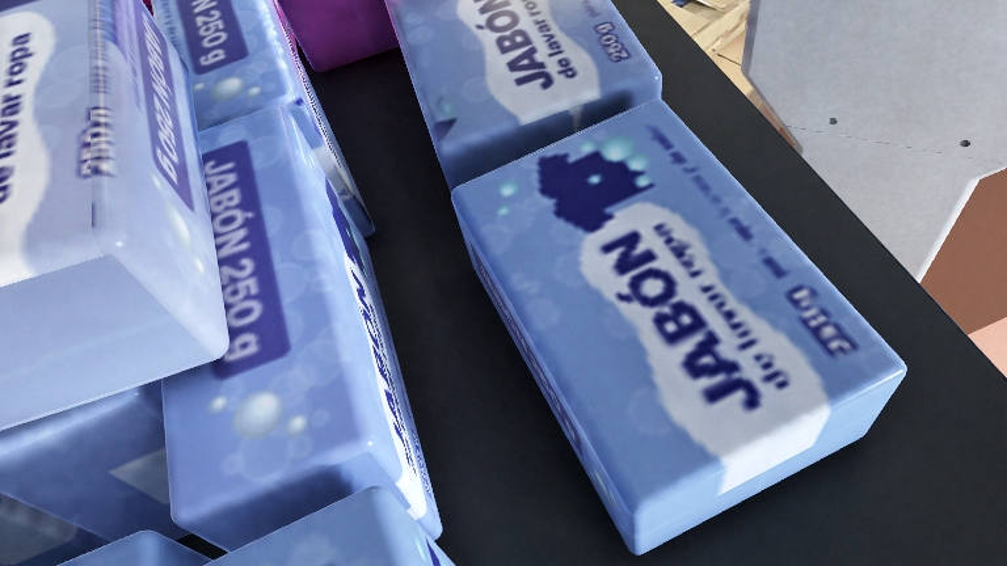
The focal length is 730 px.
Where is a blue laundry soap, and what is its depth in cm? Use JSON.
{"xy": [649, 377], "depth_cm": 15.2}
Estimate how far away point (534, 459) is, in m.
0.18
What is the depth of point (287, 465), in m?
0.12
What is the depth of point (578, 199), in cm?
18.1
